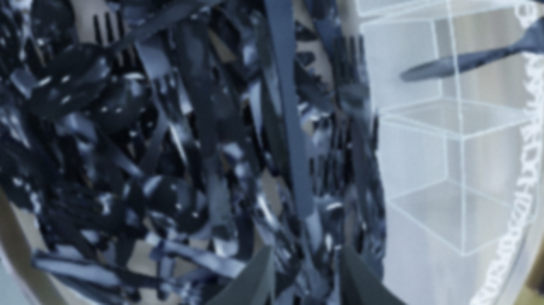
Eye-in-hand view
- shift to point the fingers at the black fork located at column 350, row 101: right: 28mm / up: 5mm
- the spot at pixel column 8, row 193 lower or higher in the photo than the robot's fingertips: higher
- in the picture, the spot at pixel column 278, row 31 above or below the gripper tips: above
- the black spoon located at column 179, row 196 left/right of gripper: left
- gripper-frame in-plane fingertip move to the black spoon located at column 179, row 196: left: 71mm / down: 26mm
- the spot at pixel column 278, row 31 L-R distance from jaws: left: 16mm
